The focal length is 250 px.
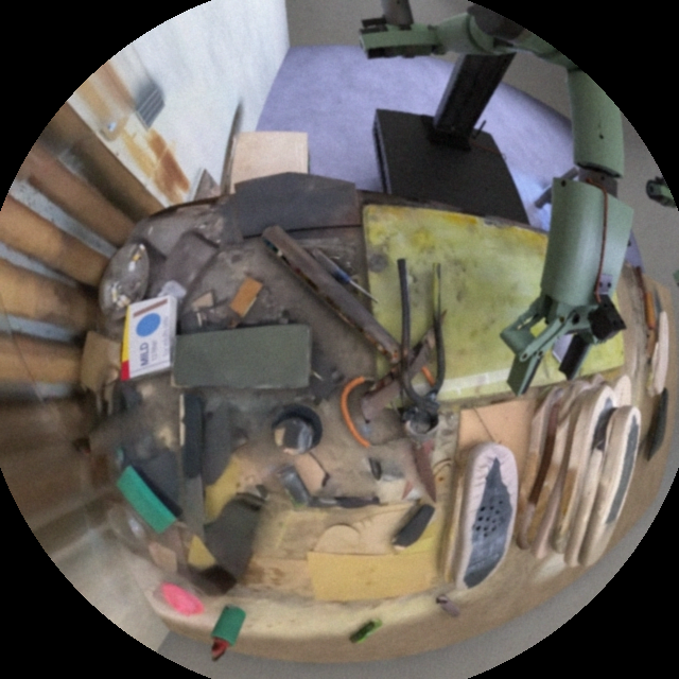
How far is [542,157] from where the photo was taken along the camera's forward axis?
116.6 centimetres

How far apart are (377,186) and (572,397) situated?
3.812ft

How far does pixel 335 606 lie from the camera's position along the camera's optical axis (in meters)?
0.24

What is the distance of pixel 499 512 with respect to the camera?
225 mm

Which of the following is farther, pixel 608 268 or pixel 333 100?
pixel 333 100

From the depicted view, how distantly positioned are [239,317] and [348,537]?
0.33 meters

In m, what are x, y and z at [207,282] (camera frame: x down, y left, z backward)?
(-0.075, 0.176, -0.295)

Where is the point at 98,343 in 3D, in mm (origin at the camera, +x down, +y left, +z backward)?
(6, 398, -275)

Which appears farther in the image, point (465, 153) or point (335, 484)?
point (465, 153)

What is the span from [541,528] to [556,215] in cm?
38.6

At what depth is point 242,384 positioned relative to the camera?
0.26 m

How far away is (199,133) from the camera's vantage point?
56.8cm

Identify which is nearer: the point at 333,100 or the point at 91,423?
the point at 91,423

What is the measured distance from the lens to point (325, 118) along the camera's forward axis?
3.605 ft

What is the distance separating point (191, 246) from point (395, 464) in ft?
1.33

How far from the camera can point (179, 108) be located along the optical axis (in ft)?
1.35

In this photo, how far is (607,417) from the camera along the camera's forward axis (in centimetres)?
16.8
